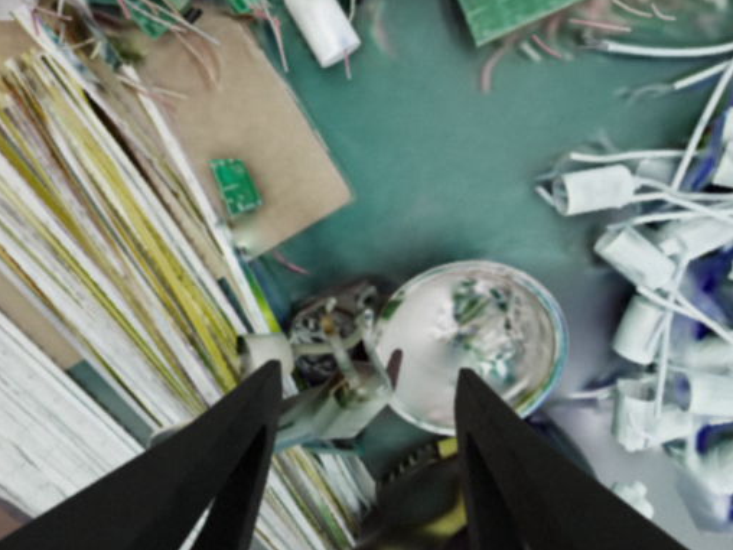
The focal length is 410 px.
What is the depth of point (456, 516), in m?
0.331
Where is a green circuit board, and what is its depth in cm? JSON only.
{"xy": [234, 186], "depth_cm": 25.9}
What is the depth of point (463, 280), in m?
0.288
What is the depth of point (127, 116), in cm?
24.9
